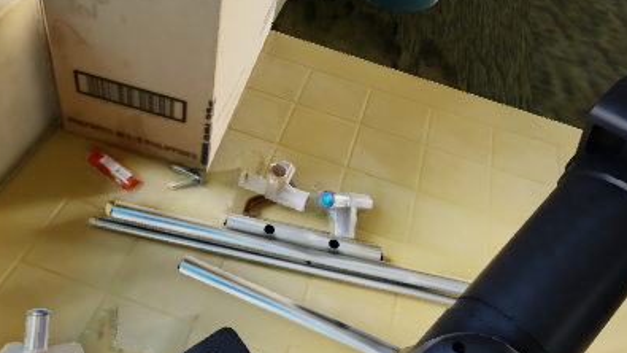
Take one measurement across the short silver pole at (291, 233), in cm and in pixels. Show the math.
Actual size ≈ 20.2 cm
Edge pixels: (227, 219), (382, 254)
Apparent size = √((382 − 227)² + (254 − 219)²) = 159 px
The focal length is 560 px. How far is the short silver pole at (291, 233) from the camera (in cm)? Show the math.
Depth = focal length × actual size / apparent size = 560 × 20.2 / 159 = 71.1 cm
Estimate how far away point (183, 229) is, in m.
0.693
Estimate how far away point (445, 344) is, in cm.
30.6
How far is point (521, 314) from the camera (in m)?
0.325
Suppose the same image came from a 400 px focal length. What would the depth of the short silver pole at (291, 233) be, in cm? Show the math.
Depth = focal length × actual size / apparent size = 400 × 20.2 / 159 = 50.8 cm
